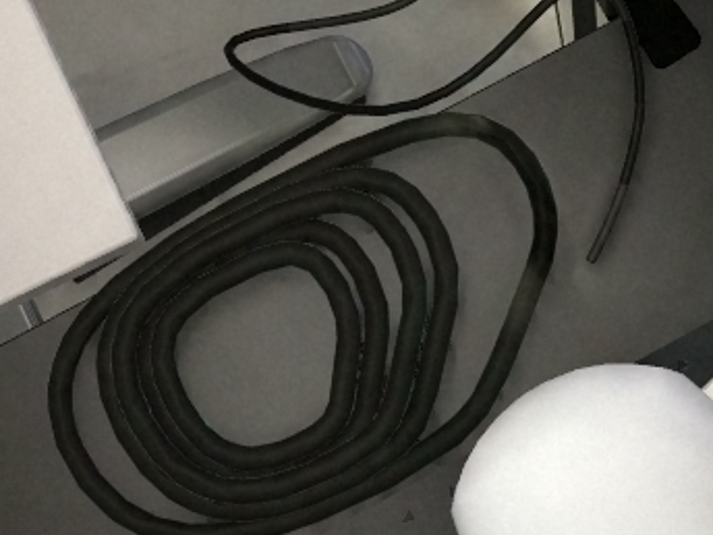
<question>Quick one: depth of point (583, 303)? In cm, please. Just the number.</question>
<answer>132</answer>
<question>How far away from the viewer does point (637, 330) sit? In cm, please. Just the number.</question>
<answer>132</answer>
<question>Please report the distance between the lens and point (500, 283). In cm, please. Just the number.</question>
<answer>133</answer>
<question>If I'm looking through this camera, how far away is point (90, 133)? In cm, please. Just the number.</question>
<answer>141</answer>
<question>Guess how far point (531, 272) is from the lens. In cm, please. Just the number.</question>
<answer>131</answer>
